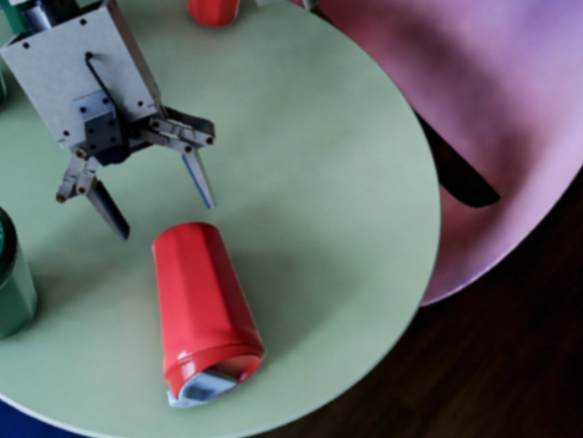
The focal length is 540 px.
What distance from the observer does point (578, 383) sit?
1329 mm

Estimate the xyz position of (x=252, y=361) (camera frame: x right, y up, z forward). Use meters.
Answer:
(-0.034, -0.123, 0.464)

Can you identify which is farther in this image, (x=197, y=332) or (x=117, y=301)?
(x=117, y=301)

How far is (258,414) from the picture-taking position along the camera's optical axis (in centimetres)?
48.5

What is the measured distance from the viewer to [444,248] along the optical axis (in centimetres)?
82.6

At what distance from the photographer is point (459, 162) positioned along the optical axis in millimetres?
1587

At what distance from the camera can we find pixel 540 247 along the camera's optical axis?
150.0cm

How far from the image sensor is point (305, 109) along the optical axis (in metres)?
0.667

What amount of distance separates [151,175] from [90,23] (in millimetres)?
233

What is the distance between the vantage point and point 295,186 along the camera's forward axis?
2.000 feet

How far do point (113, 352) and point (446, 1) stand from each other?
78.0cm

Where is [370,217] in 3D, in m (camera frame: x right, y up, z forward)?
(0.089, 0.001, 0.610)

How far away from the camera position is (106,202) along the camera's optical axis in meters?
0.452

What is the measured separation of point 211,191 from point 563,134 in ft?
1.762

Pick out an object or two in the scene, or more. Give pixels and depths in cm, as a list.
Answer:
- green tumbler [9,315]: 43.2 cm
- red tumbler [194,293]: 44.8 cm

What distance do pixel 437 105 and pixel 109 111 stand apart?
0.746 m

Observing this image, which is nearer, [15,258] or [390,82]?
[15,258]

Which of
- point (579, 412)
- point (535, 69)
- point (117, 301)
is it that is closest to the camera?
point (117, 301)
